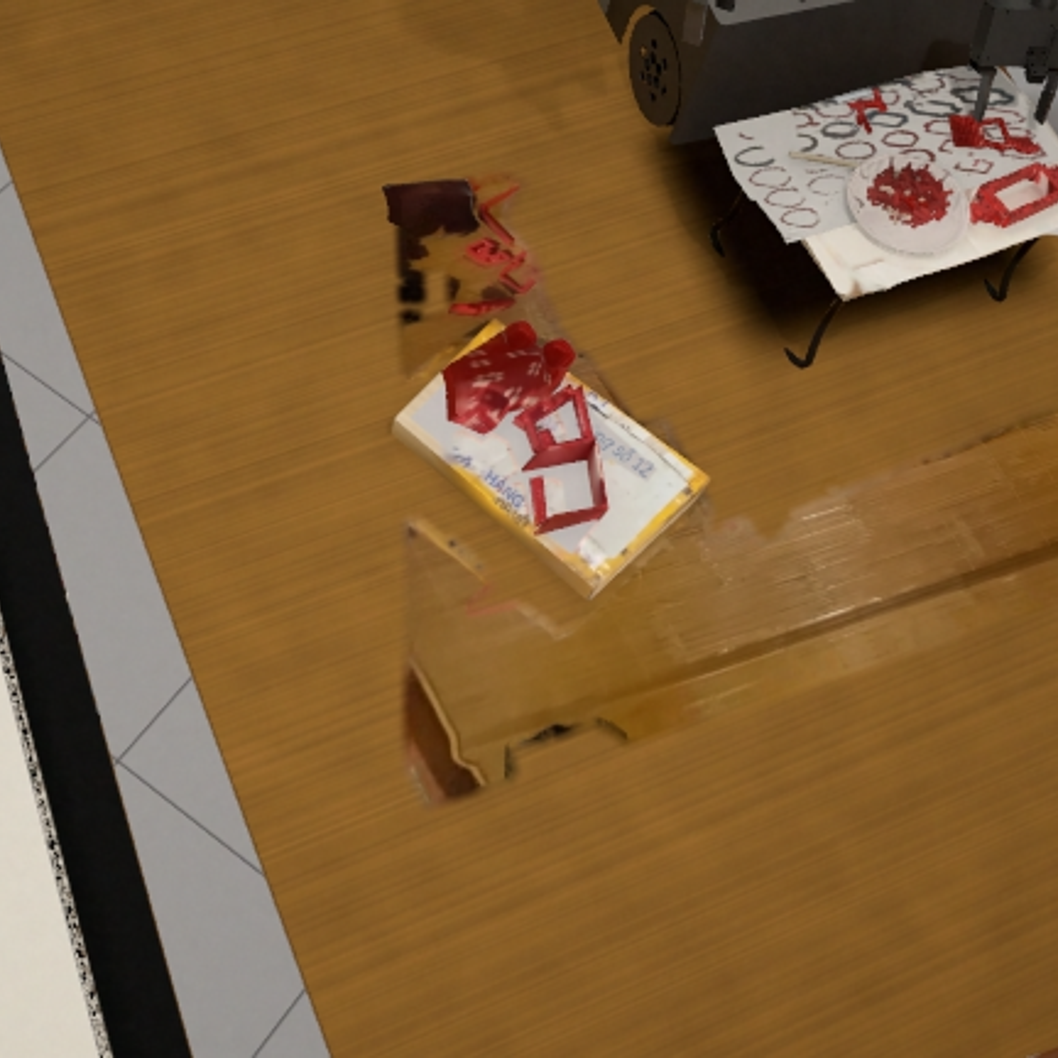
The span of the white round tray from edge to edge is 0.18 m.
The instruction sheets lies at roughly 2.45 m from the camera.
